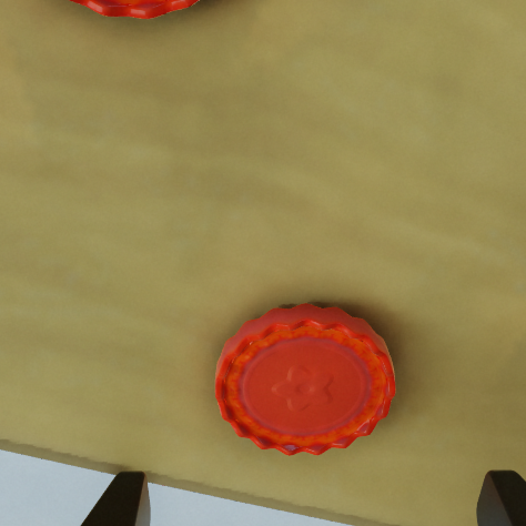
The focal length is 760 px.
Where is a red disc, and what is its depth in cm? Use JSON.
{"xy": [287, 407], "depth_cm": 13.9}
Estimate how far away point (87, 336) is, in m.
0.135
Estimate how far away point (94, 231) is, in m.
0.122
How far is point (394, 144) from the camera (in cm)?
11.2
